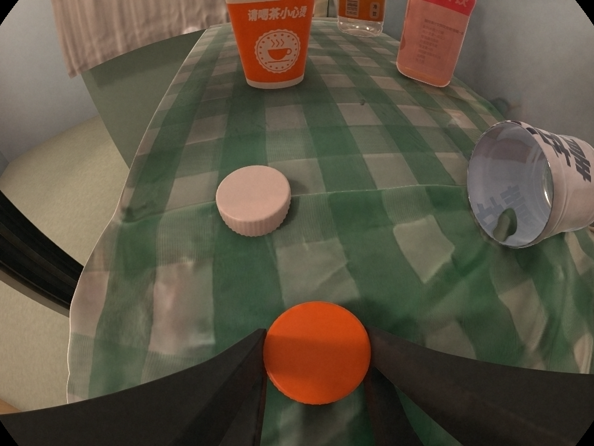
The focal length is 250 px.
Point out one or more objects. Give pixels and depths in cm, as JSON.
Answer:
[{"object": "pink drink bottle", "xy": [441, 25], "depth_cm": 17.3}, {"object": "plastic cup", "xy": [530, 182], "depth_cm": 13.6}]

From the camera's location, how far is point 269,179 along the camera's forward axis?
121 millimetres

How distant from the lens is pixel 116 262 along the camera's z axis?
0.358 ft

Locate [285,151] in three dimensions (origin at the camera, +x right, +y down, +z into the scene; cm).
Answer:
(-0.7, -4.7, 15.7)

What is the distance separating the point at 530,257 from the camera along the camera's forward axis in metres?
0.107

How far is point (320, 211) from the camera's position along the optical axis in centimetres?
12.0

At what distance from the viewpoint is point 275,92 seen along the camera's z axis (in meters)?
0.210

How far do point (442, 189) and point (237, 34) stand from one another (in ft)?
0.683

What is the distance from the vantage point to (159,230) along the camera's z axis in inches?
4.60

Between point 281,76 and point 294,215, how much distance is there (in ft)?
0.516

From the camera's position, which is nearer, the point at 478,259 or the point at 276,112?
the point at 478,259

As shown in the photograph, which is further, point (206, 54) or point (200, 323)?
point (206, 54)

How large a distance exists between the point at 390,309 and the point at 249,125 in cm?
15.8

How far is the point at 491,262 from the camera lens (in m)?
0.102

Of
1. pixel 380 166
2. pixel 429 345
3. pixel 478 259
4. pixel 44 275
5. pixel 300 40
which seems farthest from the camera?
pixel 44 275

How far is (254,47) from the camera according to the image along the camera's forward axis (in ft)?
0.573

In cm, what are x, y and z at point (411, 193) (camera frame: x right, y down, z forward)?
(6.4, -1.7, 12.7)

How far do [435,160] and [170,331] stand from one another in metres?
0.195
